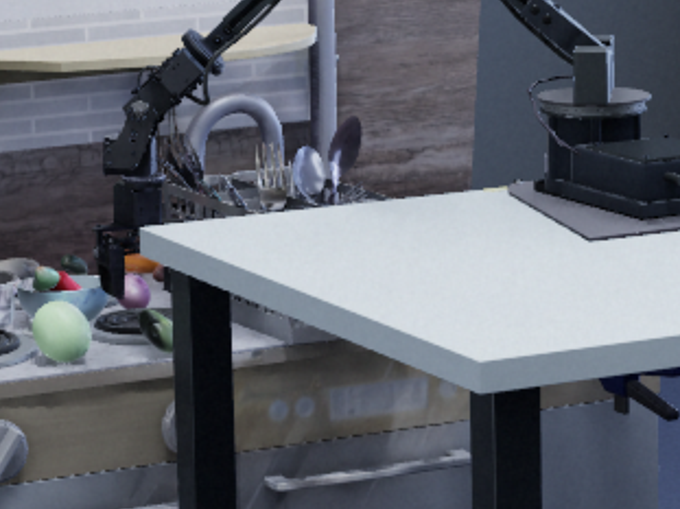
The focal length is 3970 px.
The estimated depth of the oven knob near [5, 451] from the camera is 3.55 m.
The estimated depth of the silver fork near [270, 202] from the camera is 3.77 m.
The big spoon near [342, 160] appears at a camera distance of 3.84 m.
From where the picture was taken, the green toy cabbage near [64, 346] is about 3.60 m away.
